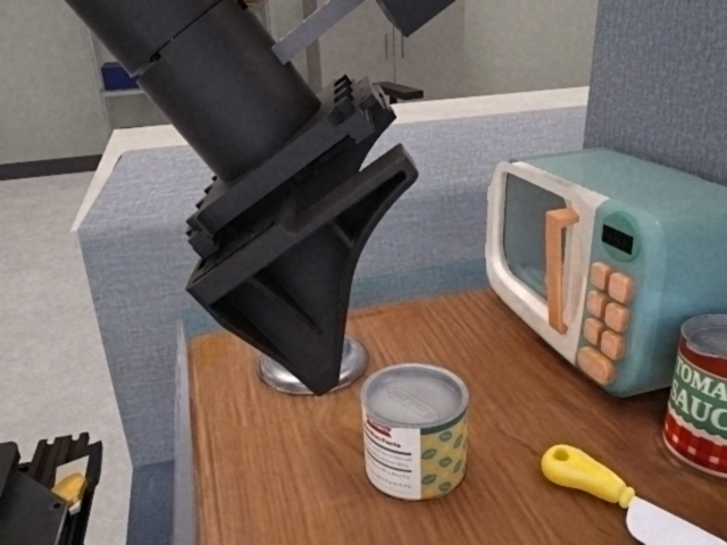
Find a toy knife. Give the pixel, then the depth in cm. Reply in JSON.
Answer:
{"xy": [641, 521], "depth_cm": 35.5}

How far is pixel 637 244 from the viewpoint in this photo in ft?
1.304

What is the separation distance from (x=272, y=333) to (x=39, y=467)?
345 mm

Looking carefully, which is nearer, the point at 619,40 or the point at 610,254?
the point at 610,254

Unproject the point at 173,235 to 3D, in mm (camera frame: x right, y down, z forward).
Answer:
(-216, -42, 719)

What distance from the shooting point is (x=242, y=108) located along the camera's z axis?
0.817 feet

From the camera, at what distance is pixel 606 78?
0.574 metres

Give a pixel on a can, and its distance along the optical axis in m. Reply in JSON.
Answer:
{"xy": [423, 455], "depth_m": 0.369}

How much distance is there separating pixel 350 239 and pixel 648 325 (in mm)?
255

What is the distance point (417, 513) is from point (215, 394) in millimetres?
195

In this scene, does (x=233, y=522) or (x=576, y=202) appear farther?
(x=576, y=202)

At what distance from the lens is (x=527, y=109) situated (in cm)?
160.3

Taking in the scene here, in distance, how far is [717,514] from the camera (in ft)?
1.198

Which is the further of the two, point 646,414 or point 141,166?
point 141,166

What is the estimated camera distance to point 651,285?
399 millimetres

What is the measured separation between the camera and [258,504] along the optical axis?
1.269 ft

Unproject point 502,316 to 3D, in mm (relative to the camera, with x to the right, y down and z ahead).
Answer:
(129, 41, 587)

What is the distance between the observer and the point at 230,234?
0.883 ft

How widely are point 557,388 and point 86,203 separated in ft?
2.781
